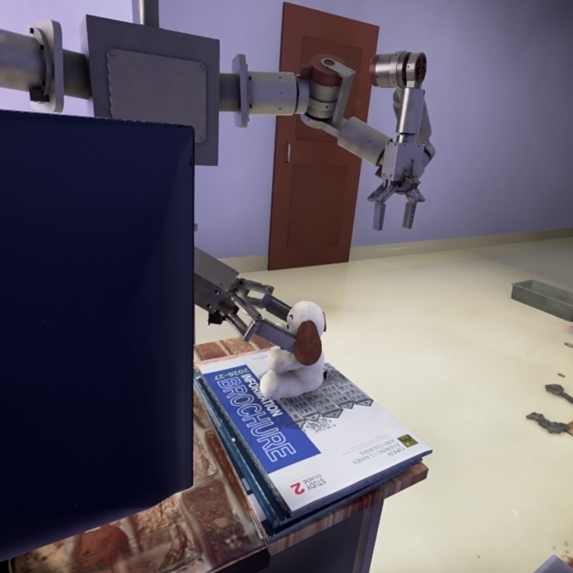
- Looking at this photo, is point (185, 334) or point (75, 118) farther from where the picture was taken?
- Point (185, 334).
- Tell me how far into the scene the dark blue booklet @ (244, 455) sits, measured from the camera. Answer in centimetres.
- About 50.4 cm.
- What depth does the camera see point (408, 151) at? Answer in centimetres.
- About 89.6 cm.
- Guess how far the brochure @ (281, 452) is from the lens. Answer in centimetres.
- About 49.5 cm.
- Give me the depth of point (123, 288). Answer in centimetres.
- About 28.8 cm.
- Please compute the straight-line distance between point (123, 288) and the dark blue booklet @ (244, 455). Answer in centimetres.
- About 30.6 cm.
